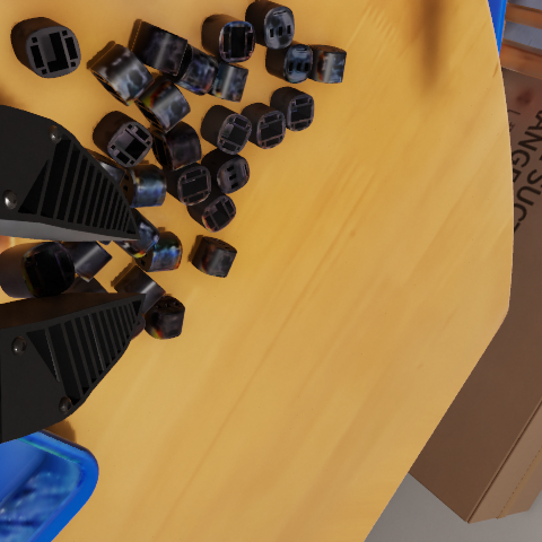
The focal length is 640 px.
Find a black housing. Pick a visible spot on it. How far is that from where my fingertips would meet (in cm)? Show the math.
Where the fingertips would meet: pixel (97, 267), depth: about 18.3 cm
Black housing: pixel (43, 272), depth: about 18.3 cm
Ahead = object depth - fingertip depth = 18.3 - 18.3 = 0.0 cm
Right of the fingertips: about -1.5 cm
Down from the fingertips: about 0.2 cm
Total distance = sqrt(ahead^2 + right^2 + down^2) = sqrt(0.0^2 + (-1.5)^2 + 0.2^2) = 1.5 cm
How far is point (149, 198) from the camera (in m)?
0.234
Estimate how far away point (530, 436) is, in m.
1.424
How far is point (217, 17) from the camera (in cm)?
23.2
